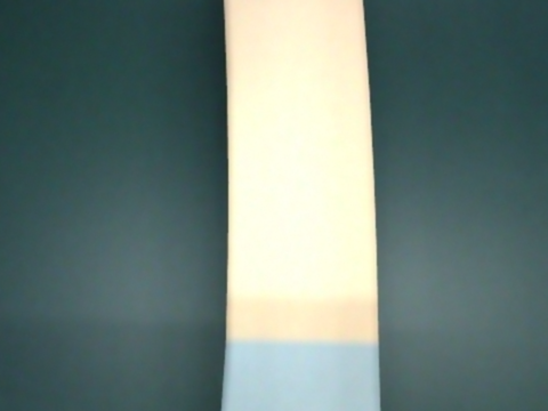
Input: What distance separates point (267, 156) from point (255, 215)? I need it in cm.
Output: 0.9 centimetres.
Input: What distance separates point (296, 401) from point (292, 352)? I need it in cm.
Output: 0.6 centimetres.
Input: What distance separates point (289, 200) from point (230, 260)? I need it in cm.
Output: 1.2 centimetres.
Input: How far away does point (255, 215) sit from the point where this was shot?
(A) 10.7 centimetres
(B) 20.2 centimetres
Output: (A) 10.7 centimetres
